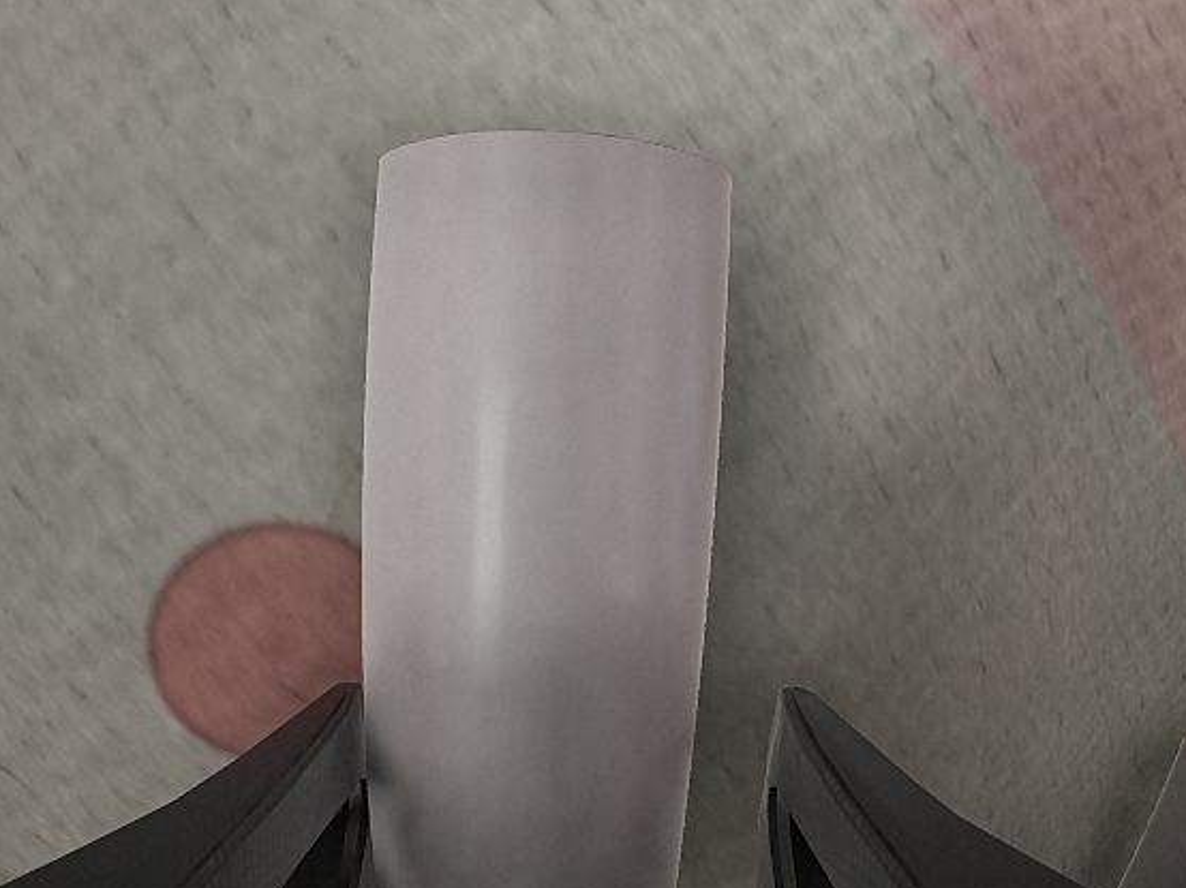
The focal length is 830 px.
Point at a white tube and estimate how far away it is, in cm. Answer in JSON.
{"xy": [568, 882], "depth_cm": 7.4}
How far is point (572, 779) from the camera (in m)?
0.073
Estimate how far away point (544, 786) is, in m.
0.073
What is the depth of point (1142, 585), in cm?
15.9
